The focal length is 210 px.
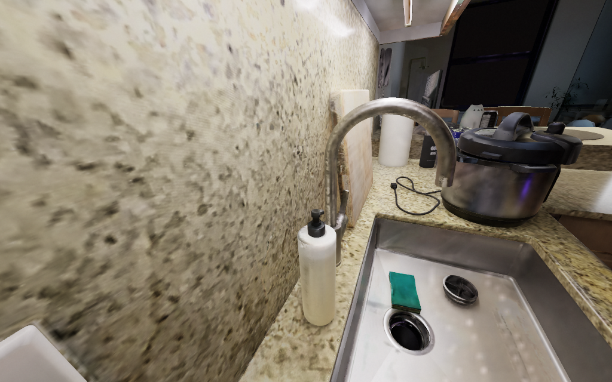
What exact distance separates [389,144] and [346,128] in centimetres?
80.3

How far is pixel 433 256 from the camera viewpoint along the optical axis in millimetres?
680

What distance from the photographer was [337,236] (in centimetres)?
45.1

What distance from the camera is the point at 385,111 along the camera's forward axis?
1.054 feet

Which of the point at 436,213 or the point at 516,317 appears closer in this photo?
the point at 516,317

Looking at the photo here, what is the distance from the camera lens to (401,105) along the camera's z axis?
1.011ft

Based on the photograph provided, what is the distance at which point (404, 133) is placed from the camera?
1024mm

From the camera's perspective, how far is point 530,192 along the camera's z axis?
52.3 centimetres

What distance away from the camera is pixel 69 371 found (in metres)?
0.126

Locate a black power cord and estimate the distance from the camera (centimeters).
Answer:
(392, 185), 85.1 centimeters

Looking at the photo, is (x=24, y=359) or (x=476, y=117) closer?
(x=24, y=359)

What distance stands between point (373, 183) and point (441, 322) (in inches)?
21.19

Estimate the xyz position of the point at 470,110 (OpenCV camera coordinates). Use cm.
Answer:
(97.2, -47.5, 123.3)

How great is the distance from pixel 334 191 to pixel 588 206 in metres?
0.881

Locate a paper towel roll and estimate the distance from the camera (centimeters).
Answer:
(395, 139), 104.0 centimeters

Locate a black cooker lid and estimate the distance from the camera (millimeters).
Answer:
[501,144], 514 millimeters

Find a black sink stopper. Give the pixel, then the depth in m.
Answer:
(469, 292), 0.554 m

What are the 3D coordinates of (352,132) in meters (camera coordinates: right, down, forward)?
(0.129, -0.160, 0.573)

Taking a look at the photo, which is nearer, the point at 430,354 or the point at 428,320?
the point at 430,354

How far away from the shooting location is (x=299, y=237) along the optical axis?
0.308 meters

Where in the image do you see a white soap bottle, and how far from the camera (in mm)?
(322, 258), 298 mm

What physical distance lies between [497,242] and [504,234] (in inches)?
1.27

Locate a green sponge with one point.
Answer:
(400,290)
